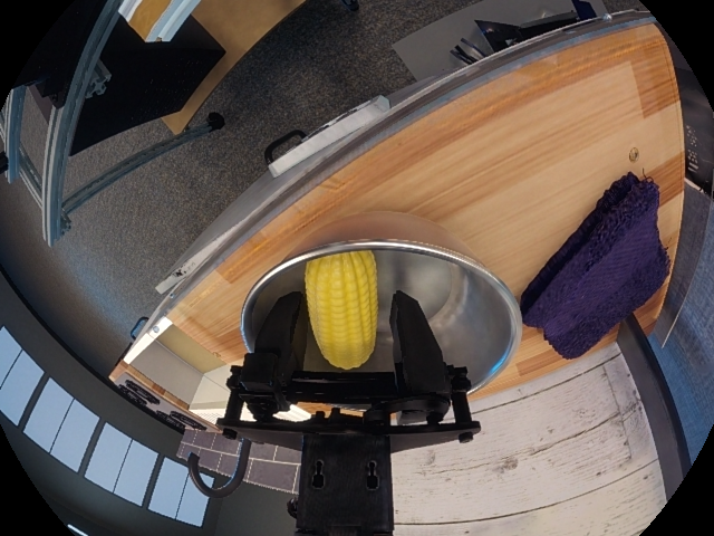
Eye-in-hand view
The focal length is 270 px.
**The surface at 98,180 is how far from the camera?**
247 millimetres.

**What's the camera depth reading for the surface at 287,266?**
76 millimetres.

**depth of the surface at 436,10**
357 millimetres.

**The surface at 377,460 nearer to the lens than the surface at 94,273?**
Yes.

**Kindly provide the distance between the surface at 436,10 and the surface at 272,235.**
605 millimetres.

